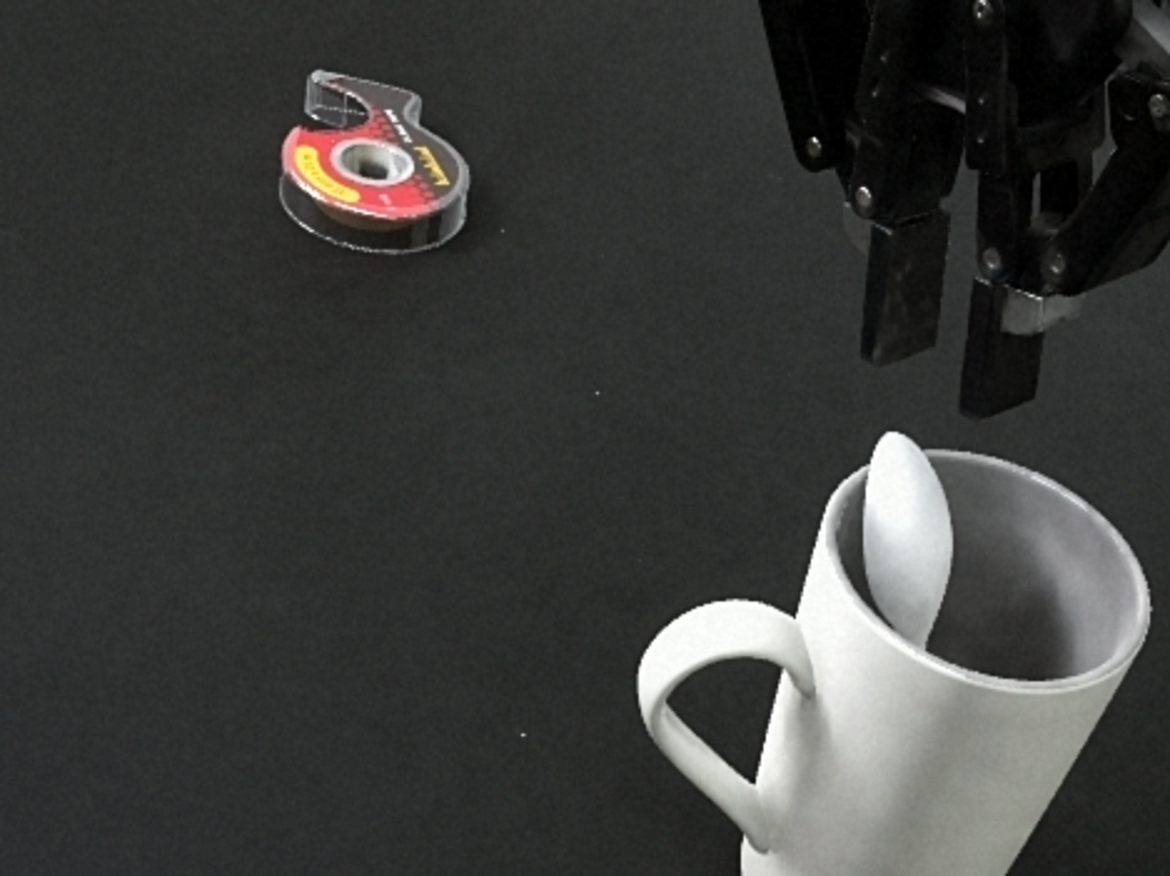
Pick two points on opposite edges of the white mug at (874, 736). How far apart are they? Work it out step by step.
True size ≈ 13.1 cm
Opposite edges: (740, 846), (1120, 535)
Size in pixels = √((1120 - 740)² + (846 - 535)²) = 491 px
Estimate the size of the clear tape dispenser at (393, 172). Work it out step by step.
True size ≈ 6.9 cm
Opposite edges: (282, 145), (468, 191)
Size in pixels = √((468 - 282)² + (191 - 145)²) = 192 px
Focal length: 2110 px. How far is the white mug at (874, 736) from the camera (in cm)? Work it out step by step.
Distance from the camera = focal length × true size / size in pixels = 2110 × 13.1 / 491 = 56.3 cm
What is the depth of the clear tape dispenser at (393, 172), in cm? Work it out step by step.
Distance from the camera = focal length × true size / size in pixels = 2110 × 6.9 / 192 = 75.8 cm
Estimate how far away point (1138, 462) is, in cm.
79.1
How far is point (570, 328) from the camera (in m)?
0.761
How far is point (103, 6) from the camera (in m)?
0.838
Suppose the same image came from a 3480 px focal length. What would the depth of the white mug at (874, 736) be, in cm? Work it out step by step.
Distance from the camera = focal length × true size / size in pixels = 3480 × 13.1 / 491 = 92.8 cm
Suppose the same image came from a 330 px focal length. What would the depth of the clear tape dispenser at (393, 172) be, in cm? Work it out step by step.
Distance from the camera = focal length × true size / size in pixels = 330 × 6.9 / 192 = 11.9 cm
